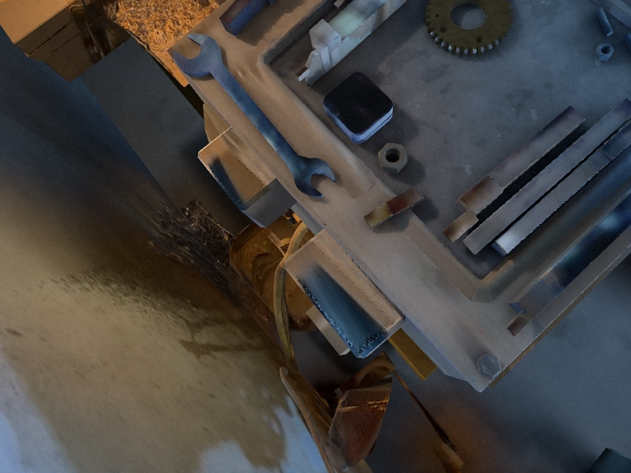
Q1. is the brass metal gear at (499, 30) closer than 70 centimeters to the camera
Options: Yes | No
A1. Yes

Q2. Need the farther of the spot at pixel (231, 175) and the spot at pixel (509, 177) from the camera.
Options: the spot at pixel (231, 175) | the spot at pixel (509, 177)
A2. the spot at pixel (231, 175)

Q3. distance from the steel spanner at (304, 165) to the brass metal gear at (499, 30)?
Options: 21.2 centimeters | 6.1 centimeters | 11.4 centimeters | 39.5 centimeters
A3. 21.2 centimeters

